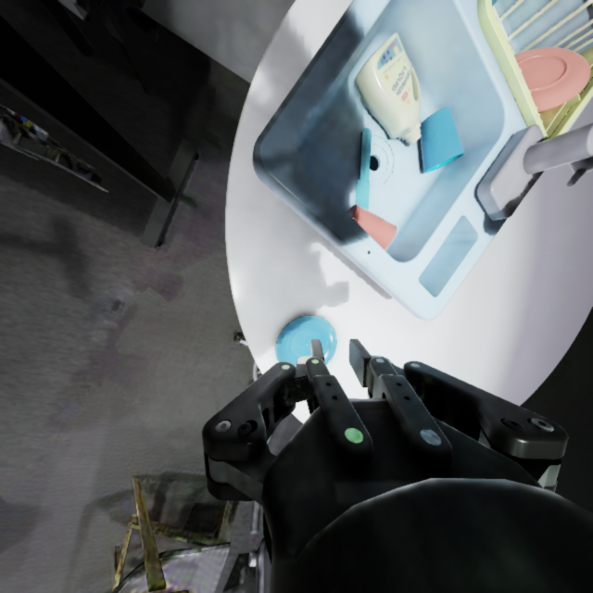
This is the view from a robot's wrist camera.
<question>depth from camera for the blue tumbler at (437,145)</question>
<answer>About 0.226 metres</answer>
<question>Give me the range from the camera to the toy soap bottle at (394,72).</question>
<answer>About 0.198 metres</answer>
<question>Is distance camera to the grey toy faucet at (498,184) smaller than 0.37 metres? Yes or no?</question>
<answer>Yes</answer>
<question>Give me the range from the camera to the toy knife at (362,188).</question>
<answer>About 0.238 metres</answer>
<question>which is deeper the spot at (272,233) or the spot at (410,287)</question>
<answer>The spot at (272,233)</answer>
